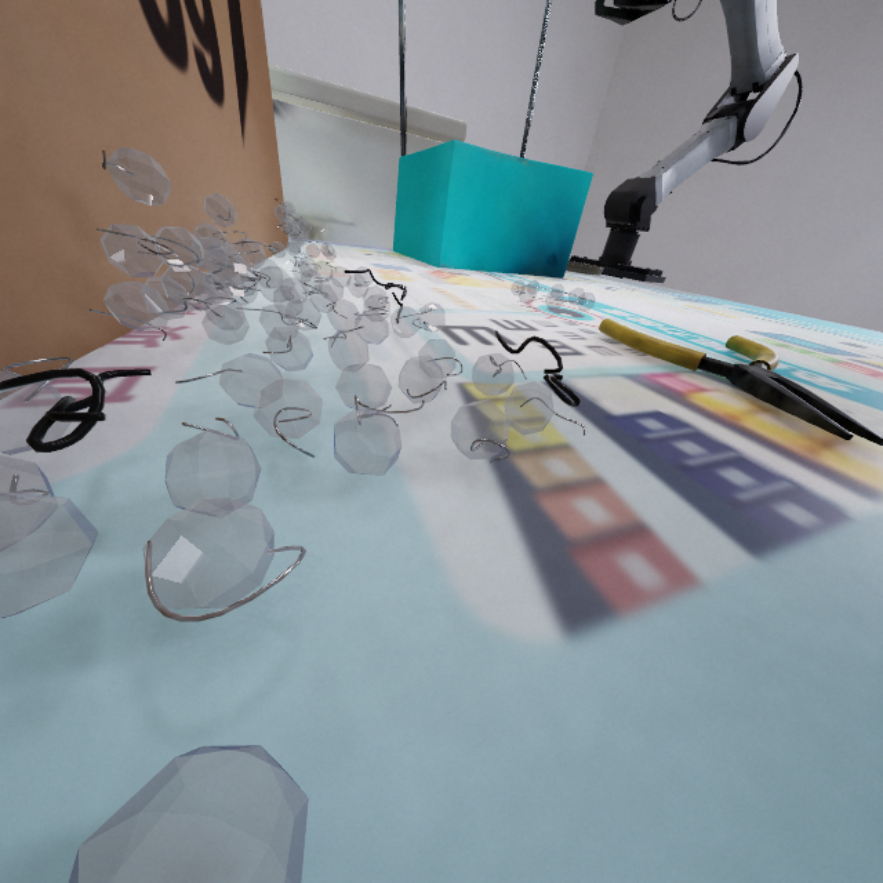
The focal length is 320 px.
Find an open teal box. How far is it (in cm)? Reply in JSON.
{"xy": [524, 213], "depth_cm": 38.4}
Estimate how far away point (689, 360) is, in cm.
14.4
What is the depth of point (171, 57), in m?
0.135
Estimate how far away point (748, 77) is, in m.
0.612
